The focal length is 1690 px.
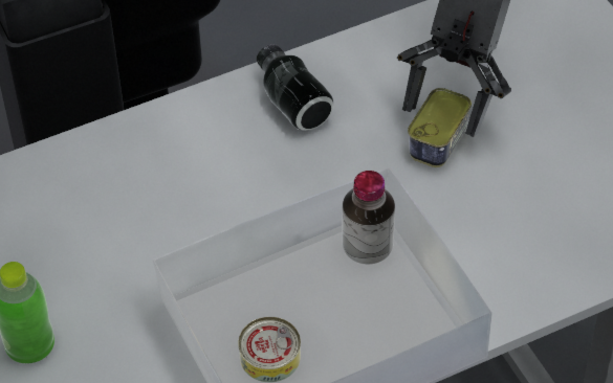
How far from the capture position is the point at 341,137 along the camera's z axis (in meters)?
2.304

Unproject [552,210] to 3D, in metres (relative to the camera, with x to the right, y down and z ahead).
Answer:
(0.321, 0.025, 2.219)

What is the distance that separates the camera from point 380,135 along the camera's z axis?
90.79 inches

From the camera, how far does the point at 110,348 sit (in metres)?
2.088

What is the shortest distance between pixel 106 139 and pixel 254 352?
429 millimetres

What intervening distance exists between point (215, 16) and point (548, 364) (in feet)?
3.557

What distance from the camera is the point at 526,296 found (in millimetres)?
2132

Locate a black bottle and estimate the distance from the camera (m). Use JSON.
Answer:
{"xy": [284, 76], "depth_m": 2.290}

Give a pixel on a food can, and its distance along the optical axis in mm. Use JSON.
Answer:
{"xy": [264, 359], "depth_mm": 2037}

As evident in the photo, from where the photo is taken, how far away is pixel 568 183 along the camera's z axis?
224.8 cm

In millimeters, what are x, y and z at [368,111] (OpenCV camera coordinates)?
(85, -110, 2334)

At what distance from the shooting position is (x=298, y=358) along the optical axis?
2.051 meters

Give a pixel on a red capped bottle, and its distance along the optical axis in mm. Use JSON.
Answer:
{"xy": [374, 238], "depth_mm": 2110}

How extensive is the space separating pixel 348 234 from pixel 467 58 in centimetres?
29.0

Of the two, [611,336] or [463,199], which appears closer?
[463,199]

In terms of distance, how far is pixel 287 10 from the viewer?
11.779ft

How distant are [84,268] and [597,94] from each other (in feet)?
2.452

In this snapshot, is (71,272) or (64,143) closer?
(71,272)

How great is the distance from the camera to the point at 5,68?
99.09 inches

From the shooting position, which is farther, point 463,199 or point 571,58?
point 571,58

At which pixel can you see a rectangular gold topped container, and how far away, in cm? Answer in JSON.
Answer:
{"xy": [442, 128], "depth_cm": 225.0}
